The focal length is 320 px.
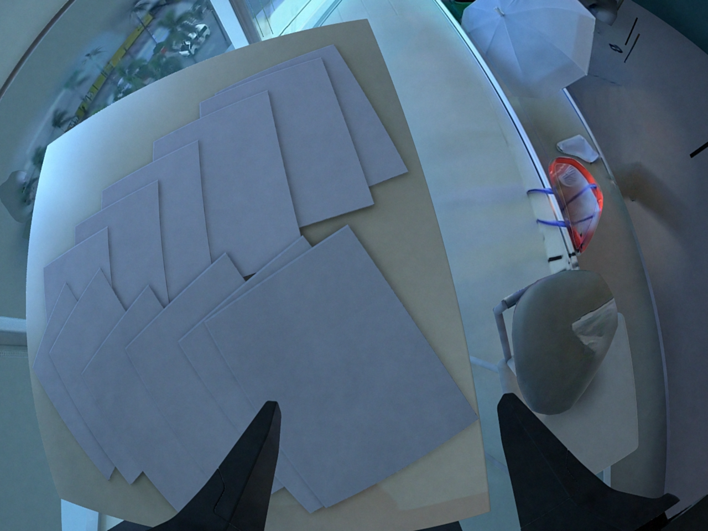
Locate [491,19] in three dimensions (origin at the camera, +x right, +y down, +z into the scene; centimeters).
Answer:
(76.0, -135.9, 131.0)

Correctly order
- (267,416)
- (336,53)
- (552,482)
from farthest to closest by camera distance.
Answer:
(336,53), (267,416), (552,482)

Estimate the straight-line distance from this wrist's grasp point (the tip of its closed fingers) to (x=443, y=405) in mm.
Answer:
259

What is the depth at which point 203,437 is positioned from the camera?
34.4 cm

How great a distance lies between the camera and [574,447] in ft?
1.81

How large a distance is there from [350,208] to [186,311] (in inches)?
9.78

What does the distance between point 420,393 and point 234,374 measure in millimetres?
219

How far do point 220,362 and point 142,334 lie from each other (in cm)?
13.1

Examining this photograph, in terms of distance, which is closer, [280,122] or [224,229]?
[224,229]

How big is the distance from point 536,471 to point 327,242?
325 mm

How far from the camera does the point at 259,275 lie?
1.236 ft

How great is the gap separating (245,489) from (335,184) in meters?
0.36

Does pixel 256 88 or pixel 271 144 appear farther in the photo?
pixel 256 88

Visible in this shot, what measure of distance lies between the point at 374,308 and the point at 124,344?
36.0 cm

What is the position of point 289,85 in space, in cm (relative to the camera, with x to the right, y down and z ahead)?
(-9.9, -27.6, 43.6)

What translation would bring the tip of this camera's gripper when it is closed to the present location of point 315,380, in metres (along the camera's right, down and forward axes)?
(-0.059, 0.076, 0.237)

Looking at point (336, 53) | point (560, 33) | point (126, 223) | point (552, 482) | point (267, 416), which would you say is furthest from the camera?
point (560, 33)

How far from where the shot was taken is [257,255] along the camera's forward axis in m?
0.39

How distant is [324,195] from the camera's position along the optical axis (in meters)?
0.39

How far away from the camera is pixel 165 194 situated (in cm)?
41.8

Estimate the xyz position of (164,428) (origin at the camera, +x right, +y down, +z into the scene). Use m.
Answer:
(-0.259, 0.222, 0.350)

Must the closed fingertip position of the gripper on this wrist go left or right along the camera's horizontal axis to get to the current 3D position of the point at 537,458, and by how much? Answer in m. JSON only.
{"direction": "right", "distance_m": 0.045}

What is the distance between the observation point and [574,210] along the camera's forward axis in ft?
3.90

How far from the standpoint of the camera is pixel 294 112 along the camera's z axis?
1.392 feet

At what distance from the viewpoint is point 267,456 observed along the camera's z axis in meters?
0.09

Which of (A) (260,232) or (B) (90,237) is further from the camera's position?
(B) (90,237)

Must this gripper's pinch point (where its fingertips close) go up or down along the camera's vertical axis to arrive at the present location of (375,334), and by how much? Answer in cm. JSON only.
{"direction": "down", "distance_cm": 2.3}
